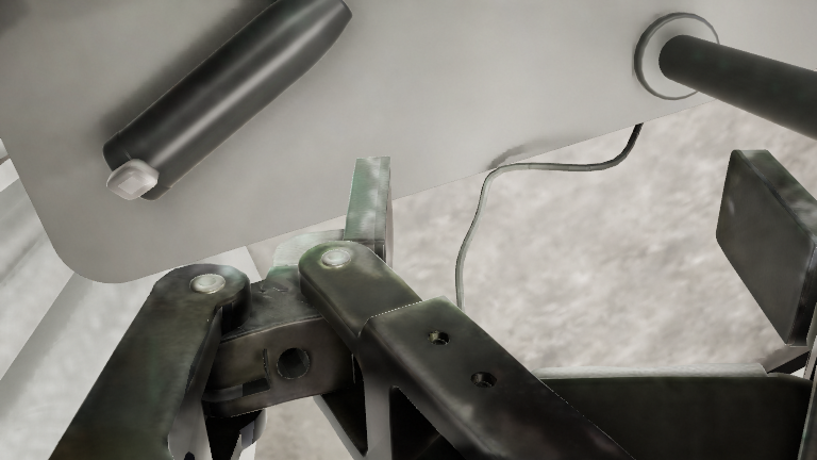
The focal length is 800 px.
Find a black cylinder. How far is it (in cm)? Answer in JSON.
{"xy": [252, 82], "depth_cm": 41.0}
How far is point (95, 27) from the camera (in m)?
0.426
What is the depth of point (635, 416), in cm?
9.3
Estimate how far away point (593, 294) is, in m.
1.519
